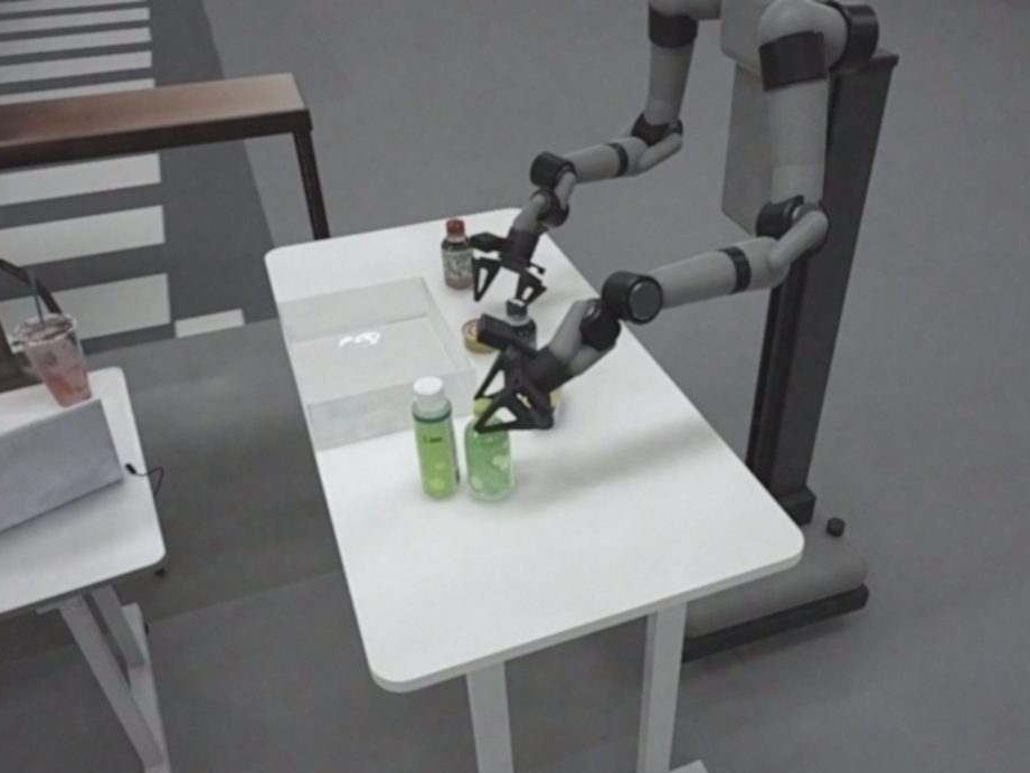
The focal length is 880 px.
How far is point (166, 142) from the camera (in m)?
2.11
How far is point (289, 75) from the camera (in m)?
2.41
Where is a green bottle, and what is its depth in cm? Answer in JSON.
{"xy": [442, 479], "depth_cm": 122.3}
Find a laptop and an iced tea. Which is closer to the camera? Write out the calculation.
Laptop: pixel (41, 459), depth ≈ 128.5 cm
Iced tea: pixel (64, 352), depth ≈ 154.7 cm
Depths: 128.5 < 154.7
Answer: laptop
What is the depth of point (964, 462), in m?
2.52
